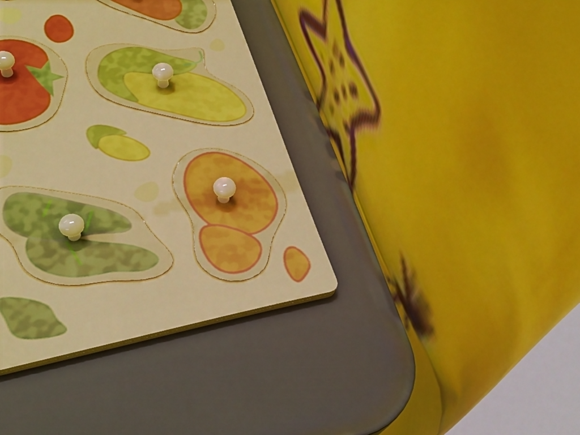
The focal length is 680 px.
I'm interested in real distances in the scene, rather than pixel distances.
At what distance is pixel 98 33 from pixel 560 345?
100.6 centimetres

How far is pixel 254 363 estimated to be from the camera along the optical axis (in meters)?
0.280

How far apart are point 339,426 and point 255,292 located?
6.5cm

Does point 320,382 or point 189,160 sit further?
point 189,160

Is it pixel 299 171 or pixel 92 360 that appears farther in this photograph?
pixel 299 171

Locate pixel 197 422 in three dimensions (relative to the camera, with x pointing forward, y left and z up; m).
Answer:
(0.265, 0.036, -0.080)

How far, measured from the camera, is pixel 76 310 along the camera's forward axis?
27.5 cm

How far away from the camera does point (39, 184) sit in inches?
11.88

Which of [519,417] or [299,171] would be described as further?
[519,417]

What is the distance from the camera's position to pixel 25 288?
0.907ft

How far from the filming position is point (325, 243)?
31.5 cm

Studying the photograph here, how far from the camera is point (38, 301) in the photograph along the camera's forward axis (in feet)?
0.900

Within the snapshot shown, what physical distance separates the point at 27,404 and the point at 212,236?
0.100 m

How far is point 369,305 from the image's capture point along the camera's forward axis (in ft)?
0.988

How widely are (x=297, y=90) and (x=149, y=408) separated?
0.591 feet

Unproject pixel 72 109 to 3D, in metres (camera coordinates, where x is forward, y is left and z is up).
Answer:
(0.325, 0.104, 0.052)

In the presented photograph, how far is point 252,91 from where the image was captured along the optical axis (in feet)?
1.136
